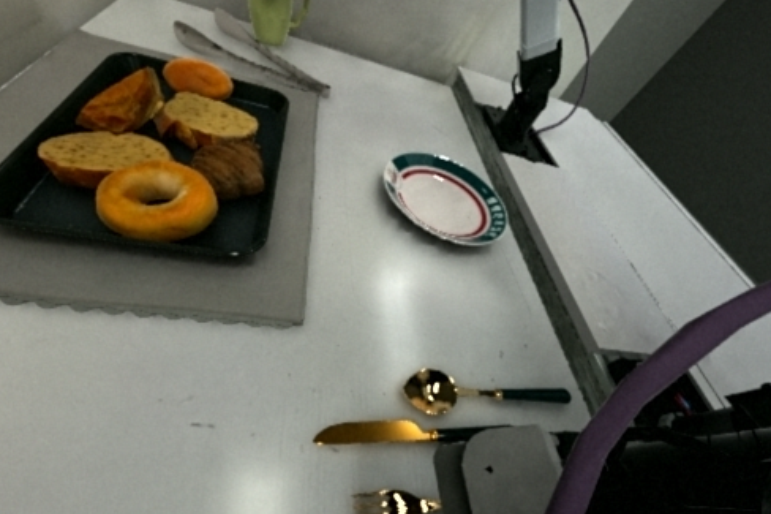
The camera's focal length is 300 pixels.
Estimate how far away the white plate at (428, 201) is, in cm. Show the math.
Actual size ≈ 20.2 cm
Edge pixels: (384, 167), (507, 229)
Size in pixels = √((507 − 384)² + (229 − 167)²) = 138 px
Distance = focal length × actual size ÷ size in pixels = 300 × 20.2 ÷ 138 = 43.9 cm
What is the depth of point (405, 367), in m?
0.304
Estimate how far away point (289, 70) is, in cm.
57.0
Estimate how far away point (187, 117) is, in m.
0.373
